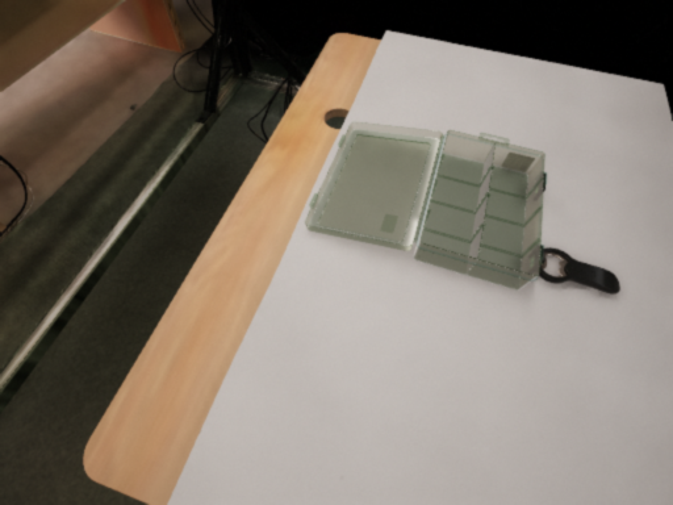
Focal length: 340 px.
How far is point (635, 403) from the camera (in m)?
0.340
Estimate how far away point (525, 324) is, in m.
0.378
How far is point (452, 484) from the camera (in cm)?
30.3
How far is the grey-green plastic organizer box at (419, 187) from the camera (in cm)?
43.2
